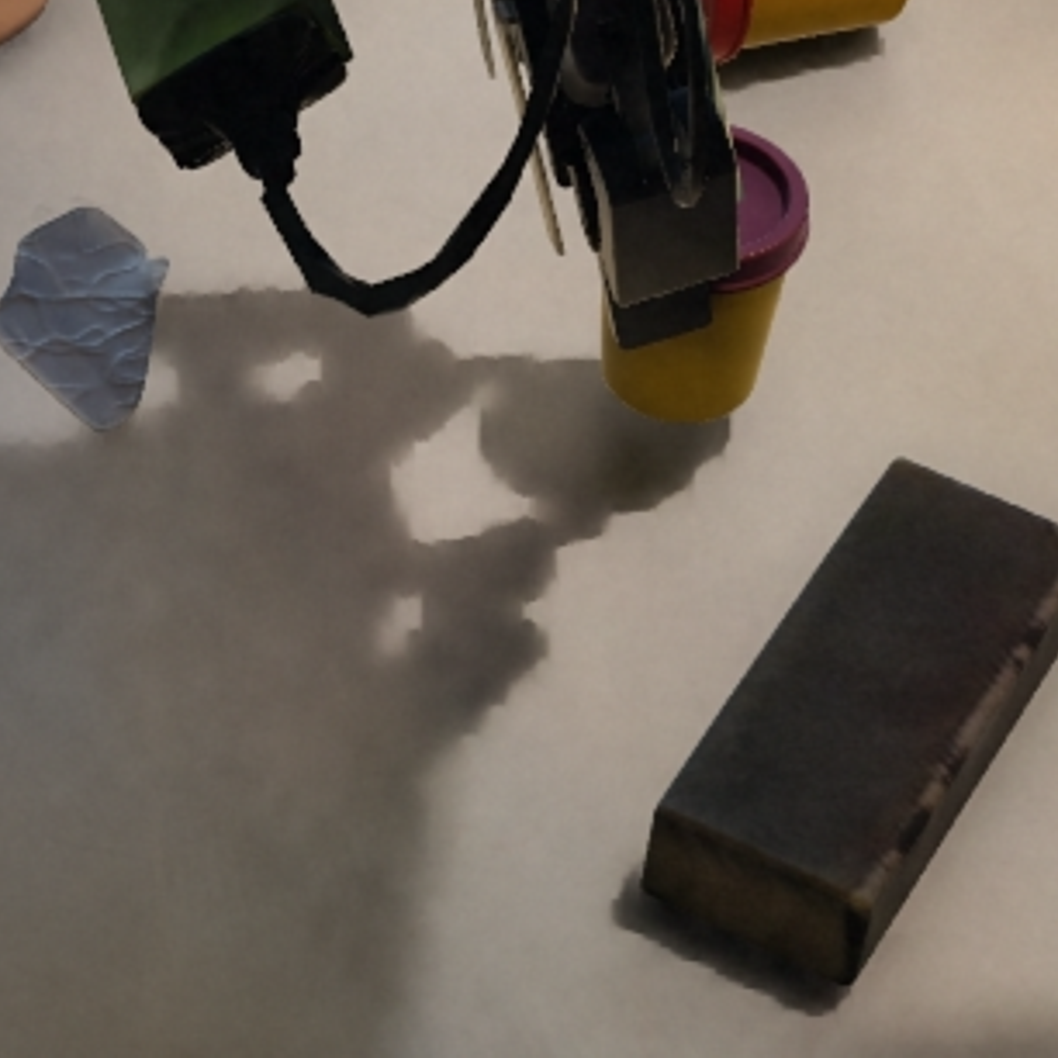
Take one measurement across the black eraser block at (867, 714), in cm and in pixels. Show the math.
Real span ≈ 5.4 cm
Edges: (764, 650), (978, 783)
Span in pixels = sqrt((978 - 764)^2 + (783 - 650)^2) = 252 px
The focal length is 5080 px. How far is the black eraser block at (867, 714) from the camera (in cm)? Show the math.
Depth = focal length * real span / span in pixels = 5080 * 5.4 / 252 = 108.9 cm
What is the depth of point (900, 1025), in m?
1.053
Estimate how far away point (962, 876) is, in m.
1.083
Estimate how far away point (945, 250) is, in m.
1.224
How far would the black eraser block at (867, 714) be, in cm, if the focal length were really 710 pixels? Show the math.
Depth = focal length * real span / span in pixels = 710 * 5.4 / 252 = 15.2 cm
